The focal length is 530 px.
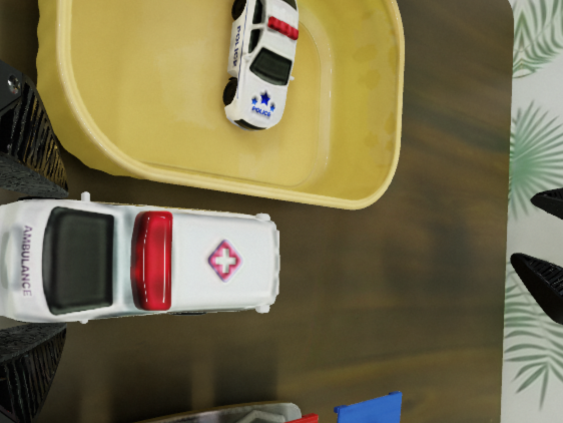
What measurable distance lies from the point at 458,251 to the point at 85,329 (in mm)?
407

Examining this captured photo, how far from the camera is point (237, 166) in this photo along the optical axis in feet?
1.219

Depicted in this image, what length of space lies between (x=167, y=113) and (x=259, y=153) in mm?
77

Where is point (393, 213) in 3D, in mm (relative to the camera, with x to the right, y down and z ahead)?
(101, 3, 496)

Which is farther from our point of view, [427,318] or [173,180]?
[427,318]

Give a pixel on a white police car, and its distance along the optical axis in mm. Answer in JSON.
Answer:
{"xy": [252, 74], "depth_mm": 352}

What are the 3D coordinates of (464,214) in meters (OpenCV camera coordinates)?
(0.192, 0.005, 0.582)

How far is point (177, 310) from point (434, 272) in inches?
15.51

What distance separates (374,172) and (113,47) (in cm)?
19.4

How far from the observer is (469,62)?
59.6cm

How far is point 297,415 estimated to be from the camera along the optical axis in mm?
384

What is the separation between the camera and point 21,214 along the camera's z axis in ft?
0.591

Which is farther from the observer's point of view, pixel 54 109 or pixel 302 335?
pixel 302 335

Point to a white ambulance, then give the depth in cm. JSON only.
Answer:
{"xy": [209, 264], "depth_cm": 19.6}

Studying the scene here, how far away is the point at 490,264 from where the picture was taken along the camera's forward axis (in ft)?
2.029

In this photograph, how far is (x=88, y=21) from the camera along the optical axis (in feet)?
0.995

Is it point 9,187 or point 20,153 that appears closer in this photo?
point 20,153

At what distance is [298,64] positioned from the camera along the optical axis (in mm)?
416

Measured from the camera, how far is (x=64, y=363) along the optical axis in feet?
0.927
